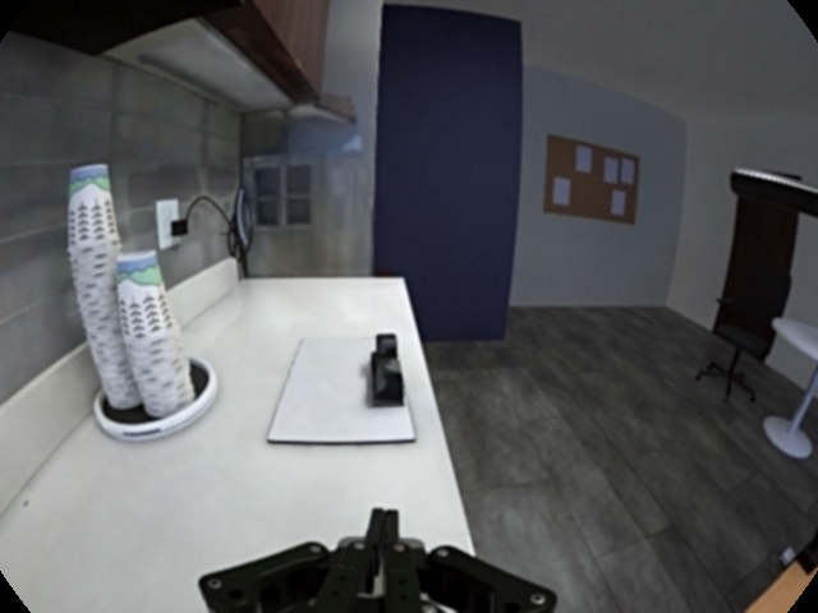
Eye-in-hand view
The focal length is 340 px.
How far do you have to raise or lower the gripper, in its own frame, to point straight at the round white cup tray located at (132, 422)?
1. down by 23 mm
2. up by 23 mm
1. down by 23 mm
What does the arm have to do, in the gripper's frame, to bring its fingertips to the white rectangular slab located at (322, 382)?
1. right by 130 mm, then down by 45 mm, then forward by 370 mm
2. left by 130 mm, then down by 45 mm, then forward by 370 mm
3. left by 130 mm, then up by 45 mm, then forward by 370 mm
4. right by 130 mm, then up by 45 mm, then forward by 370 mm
3. left by 130 mm, then up by 45 mm, then forward by 370 mm
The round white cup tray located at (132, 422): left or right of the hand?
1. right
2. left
2. left
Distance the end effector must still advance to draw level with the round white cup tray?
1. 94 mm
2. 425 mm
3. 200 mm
3. 200 mm
